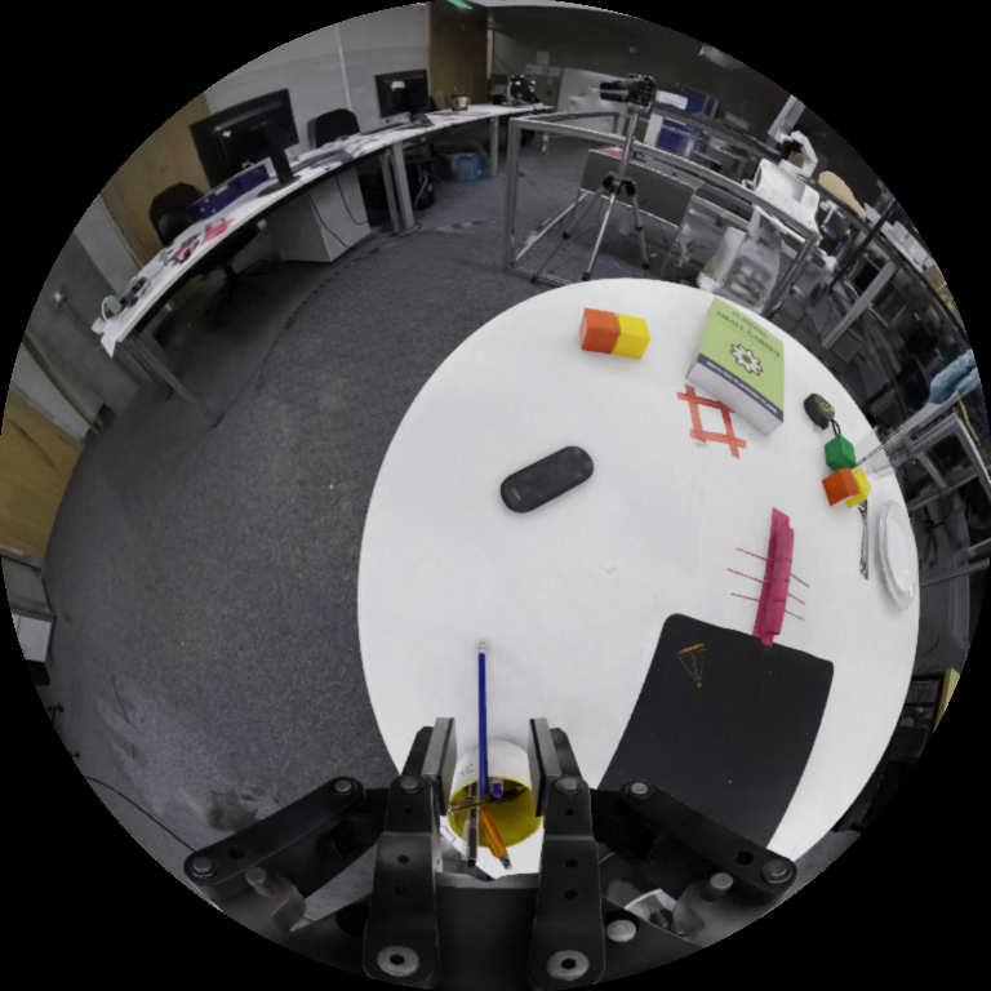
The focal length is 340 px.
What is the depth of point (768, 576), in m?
0.363
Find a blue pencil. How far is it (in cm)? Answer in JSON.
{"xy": [484, 758], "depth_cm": 21.9}
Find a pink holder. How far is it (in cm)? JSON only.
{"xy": [782, 540], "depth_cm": 36.0}
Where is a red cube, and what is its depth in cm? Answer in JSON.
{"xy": [596, 328], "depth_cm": 44.1}
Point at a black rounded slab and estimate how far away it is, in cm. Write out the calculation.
Pixel: (547, 485)
Endpoints: (536, 460), (556, 496)
Span in pixels = √((556 - 536)² + (496 - 460)²) = 41 px
Real span ≈ 4.9 cm
Depth = focal length · real span / span in pixels = 340 · 4.9 / 41 = 40.6 cm
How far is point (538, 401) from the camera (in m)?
0.449
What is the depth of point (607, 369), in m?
0.475
